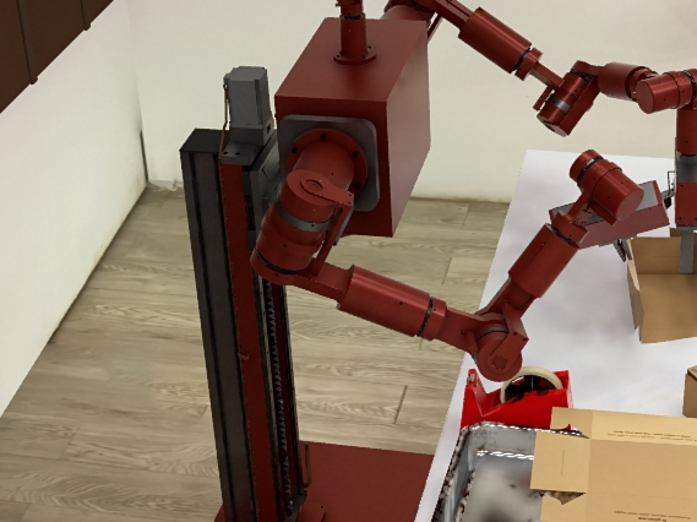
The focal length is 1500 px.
Is the spot at [212, 139] less than 200 centimeters out from the lens? Reply YES or NO. -> NO
How far away from the viewer does the spot at [217, 427] sit in centimeters? Tell me briefly. -> Somewhere near 267 centimeters.
depth from camera for the spot at [316, 265]
(in centimeters) Tell me briefly. -> Maybe 202 centimeters.
I'd like the distance from the camera to the spot at [641, 498]. (in centimeters) Tell me briefly. -> Maybe 193 centimeters.
I need to know: is the spot at [451, 505] over 130 centimeters from the camera? Reply YES or NO. -> YES
Depth reading at the spot at [395, 504] in centimeters? Tell me briefly. -> Close to 288 centimeters.
Where along the depth axis is the spot at [333, 145], counting from the camera in centimeters? Tell me briefly. -> Depth: 213 centimeters.
In the actual world, the spot at [641, 498] is how far from the spot at [212, 139] in centimeters? Tell me briefly. -> 91 centimeters
